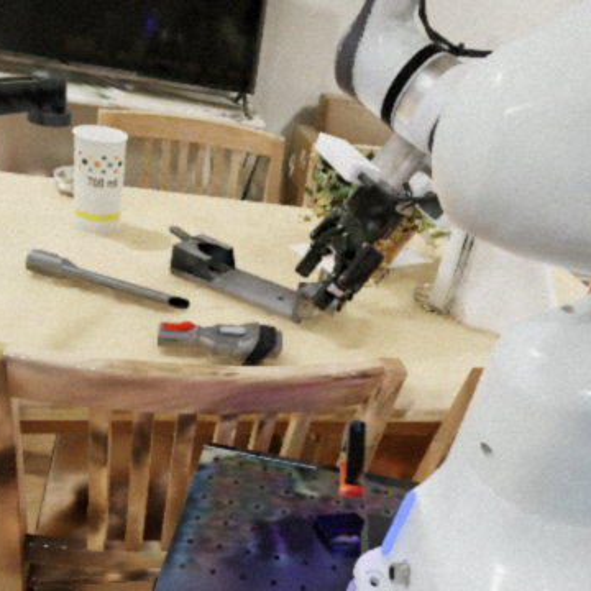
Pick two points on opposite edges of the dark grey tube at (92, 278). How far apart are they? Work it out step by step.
Real span: about 24.4 cm
Edge pixels: (26, 257), (180, 308)
Span in pixels = sqrt((180 - 26)^2 + (308 - 257)^2) = 162 px
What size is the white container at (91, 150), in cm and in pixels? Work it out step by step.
Real span: about 19.1 cm
Edge pixels: (100, 126), (100, 232)
Span in pixels = 232 - 126 = 106 px
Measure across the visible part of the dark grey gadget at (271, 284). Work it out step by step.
Real span: about 30.2 cm
Edge pixels: (171, 257), (346, 305)
Span in pixels = sqrt((346 - 171)^2 + (305 - 257)^2) = 181 px
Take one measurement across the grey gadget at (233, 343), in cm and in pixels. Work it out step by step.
Real span: about 16.8 cm
Edge pixels: (157, 343), (281, 343)
Span in pixels = 281 - 157 = 124 px
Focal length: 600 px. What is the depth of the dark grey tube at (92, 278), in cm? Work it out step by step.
Depth = focal length * real span / span in pixels = 600 * 24.4 / 162 = 90.4 cm
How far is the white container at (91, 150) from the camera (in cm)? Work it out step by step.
Depth = focal length * real span / span in pixels = 600 * 19.1 / 106 = 108.1 cm
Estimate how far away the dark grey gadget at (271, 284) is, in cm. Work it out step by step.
Depth = focal length * real span / span in pixels = 600 * 30.2 / 181 = 100.1 cm
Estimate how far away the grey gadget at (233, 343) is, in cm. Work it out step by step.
Depth = focal length * real span / span in pixels = 600 * 16.8 / 124 = 81.3 cm
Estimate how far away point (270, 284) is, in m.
1.04
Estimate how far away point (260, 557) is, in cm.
51.0
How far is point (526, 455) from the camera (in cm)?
34.4
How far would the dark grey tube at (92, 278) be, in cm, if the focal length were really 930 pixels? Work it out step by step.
Depth = focal length * real span / span in pixels = 930 * 24.4 / 162 = 140.1 cm
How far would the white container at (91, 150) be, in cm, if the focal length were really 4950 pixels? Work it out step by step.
Depth = focal length * real span / span in pixels = 4950 * 19.1 / 106 = 891.9 cm
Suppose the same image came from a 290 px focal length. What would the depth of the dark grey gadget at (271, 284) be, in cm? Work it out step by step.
Depth = focal length * real span / span in pixels = 290 * 30.2 / 181 = 48.4 cm
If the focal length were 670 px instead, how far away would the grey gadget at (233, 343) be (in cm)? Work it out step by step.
Depth = focal length * real span / span in pixels = 670 * 16.8 / 124 = 90.8 cm
